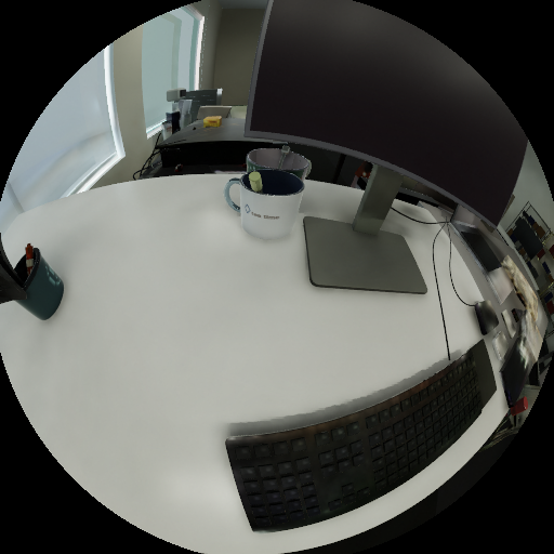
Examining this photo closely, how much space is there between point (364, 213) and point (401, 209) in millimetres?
305

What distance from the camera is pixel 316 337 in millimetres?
254

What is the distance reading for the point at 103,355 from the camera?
0.18m

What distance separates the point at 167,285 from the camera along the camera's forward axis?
0.26 m

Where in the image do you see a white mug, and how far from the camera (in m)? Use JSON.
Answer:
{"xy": [255, 208], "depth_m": 0.289}

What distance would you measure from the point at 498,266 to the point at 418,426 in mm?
925

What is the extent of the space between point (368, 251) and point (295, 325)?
21.4 centimetres

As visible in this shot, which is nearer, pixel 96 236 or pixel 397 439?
pixel 397 439

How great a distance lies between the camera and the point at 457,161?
6.08 inches

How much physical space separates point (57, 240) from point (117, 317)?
1.171ft

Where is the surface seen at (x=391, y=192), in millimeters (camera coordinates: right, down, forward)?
(219, -163, 311)

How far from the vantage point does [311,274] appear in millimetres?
303

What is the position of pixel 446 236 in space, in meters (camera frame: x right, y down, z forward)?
(0.598, -0.143, 0.507)

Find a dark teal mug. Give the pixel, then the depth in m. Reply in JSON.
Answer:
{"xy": [54, 299], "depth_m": 0.182}

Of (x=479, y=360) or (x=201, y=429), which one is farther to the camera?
(x=479, y=360)

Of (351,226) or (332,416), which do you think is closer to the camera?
(332,416)

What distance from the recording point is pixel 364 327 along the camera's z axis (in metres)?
0.27

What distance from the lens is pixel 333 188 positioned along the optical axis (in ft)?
1.66

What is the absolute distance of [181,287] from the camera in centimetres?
26.6

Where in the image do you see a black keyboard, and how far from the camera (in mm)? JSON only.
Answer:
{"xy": [396, 425], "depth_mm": 165}
